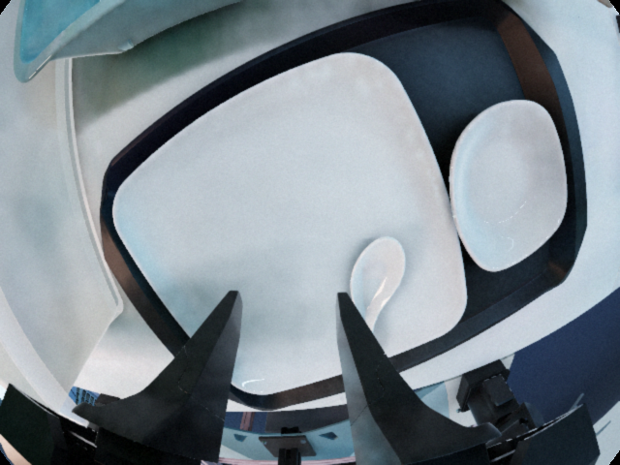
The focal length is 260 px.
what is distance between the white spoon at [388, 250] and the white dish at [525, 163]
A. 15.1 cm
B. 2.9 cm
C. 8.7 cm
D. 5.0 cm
A
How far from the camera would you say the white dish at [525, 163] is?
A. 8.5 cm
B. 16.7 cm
B
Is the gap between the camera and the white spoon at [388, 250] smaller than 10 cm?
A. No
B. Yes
A
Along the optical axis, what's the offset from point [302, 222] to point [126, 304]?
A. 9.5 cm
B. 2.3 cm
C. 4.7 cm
C
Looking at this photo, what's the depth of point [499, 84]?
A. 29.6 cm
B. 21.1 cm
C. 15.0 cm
C
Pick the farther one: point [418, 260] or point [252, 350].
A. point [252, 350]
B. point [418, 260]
A
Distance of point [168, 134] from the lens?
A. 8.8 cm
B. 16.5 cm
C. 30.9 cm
B
